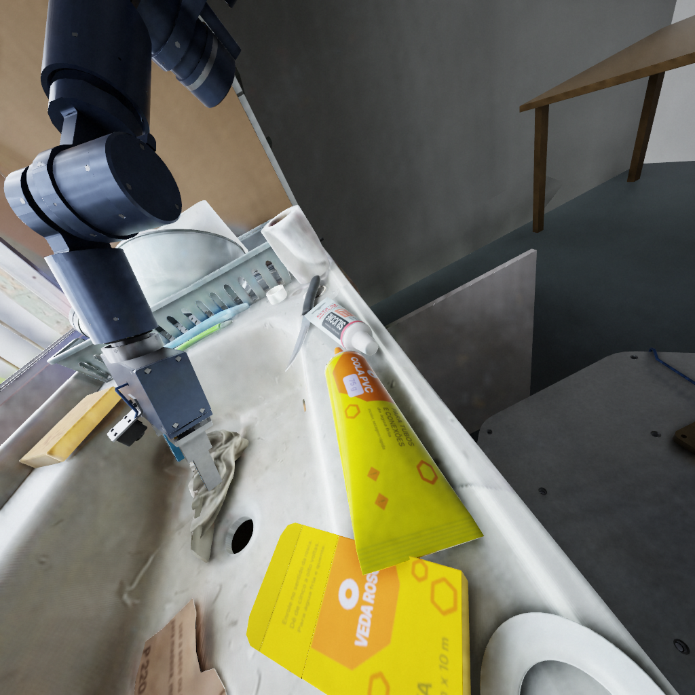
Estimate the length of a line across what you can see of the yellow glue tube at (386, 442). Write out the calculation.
Actual size ≈ 12.4 cm
Edges: (358, 352), (423, 556)
Size in pixels = √((423 - 358)² + (556 - 352)²) = 214 px
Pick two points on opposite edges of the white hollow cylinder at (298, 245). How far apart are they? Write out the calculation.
Actual size ≈ 7.0 cm
Edges: (279, 258), (316, 234)
Size in pixels = √((316 - 279)² + (258 - 234)²) = 44 px
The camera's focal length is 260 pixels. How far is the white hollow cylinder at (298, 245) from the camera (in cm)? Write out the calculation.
Distance = focal length × actual size / size in pixels = 260 × 7.0 / 44 = 41.4 cm
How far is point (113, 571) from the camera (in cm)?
27.9
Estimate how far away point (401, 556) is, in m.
0.10
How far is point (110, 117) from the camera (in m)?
0.22
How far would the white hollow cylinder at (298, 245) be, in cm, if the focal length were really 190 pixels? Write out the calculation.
Distance = focal length × actual size / size in pixels = 190 × 7.0 / 44 = 30.2 cm
